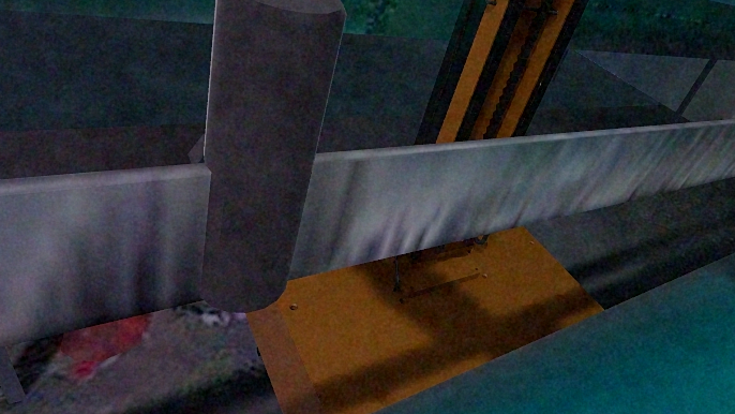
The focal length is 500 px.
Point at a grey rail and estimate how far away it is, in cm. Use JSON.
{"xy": [374, 202], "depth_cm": 11.8}
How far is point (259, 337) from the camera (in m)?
0.839
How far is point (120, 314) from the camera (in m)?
0.098
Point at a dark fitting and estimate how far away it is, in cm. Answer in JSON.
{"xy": [271, 136], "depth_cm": 8.2}
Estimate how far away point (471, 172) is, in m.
0.132
